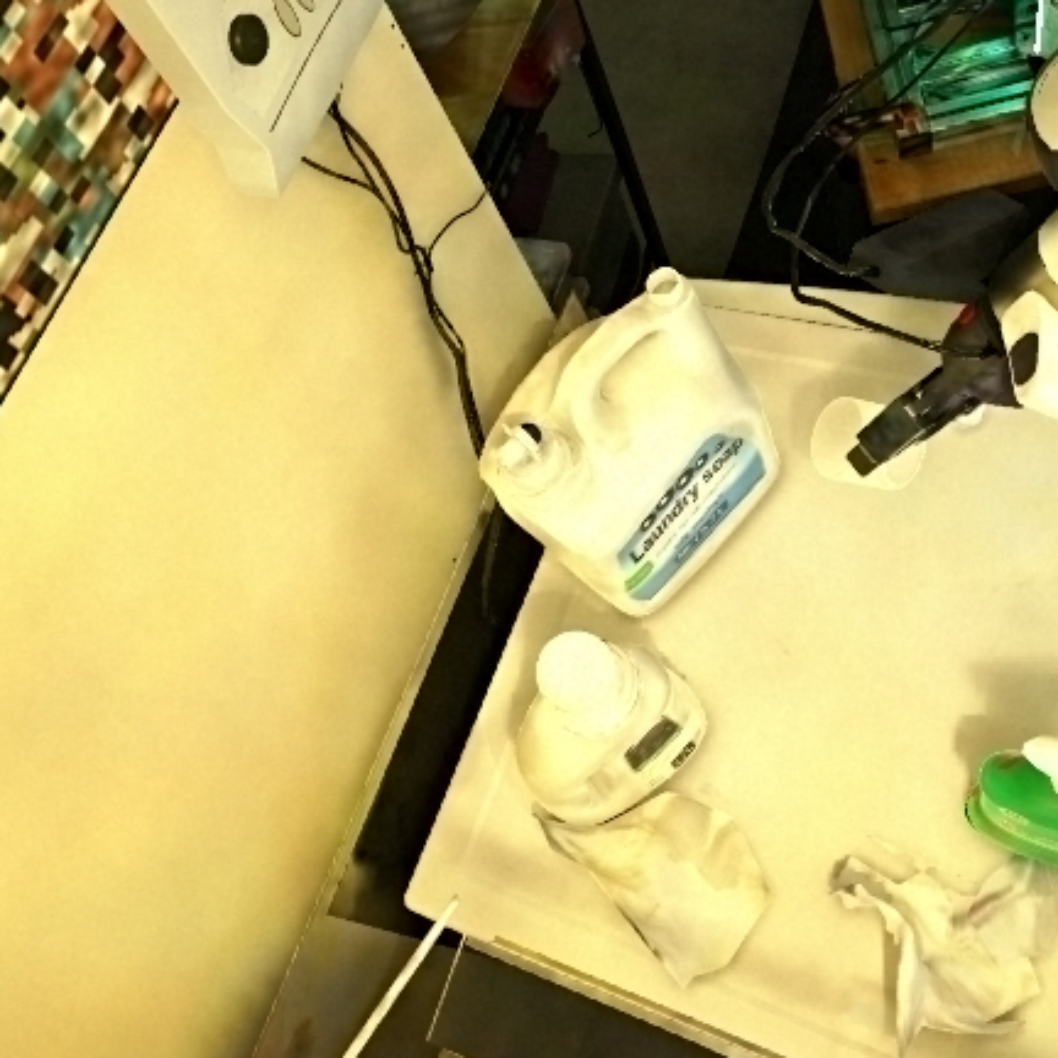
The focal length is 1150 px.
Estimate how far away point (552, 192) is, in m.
2.037
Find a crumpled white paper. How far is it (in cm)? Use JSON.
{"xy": [946, 939], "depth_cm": 85.0}
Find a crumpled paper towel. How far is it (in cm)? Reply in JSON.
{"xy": [664, 885], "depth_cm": 92.6}
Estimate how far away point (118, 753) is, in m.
0.802
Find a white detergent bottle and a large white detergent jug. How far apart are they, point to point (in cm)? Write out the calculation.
White detergent bottle: at (664, 723), depth ≈ 88.7 cm
Large white detergent jug: at (591, 446), depth ≈ 90.6 cm
Gap across the image ≈ 22.1 cm
Depth gap = 90.6 - 88.7 = 1.9 cm
Distance = √(gap across the image² + depth gap²) = √(22.1² + 1.9²) = 22.2 cm
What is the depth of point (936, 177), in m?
1.415
